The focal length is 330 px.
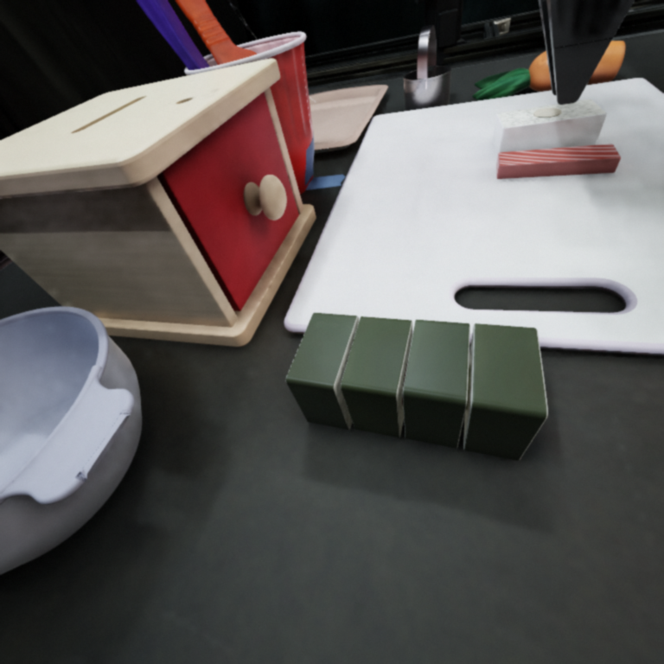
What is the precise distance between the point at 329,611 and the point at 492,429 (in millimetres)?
81

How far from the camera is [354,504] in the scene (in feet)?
0.423

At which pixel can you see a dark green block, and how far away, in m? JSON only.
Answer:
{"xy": [499, 430], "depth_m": 0.114}

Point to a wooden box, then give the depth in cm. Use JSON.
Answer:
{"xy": [226, 220], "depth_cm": 18.1}

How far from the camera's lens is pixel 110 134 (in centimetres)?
14.6

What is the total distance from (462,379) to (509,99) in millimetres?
396

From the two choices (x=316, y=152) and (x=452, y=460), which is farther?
(x=316, y=152)

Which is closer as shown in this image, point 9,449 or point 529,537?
point 529,537

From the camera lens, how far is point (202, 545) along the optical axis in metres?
0.129

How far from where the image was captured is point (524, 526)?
0.374 feet

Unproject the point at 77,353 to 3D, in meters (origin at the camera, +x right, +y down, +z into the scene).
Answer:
(-0.144, 0.012, 0.187)

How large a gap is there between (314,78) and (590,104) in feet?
1.678

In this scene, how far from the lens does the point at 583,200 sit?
218 mm

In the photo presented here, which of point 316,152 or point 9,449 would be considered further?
point 316,152

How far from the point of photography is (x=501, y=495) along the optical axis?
0.398 feet

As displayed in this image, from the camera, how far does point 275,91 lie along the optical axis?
0.250m

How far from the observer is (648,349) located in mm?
142

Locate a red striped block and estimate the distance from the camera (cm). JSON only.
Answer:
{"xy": [602, 156], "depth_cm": 23.0}

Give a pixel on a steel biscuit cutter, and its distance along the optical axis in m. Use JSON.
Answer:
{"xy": [429, 85], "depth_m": 0.387}

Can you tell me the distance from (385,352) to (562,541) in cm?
8.5

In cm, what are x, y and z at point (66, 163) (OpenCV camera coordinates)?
(-10.1, -6.4, 12.6)
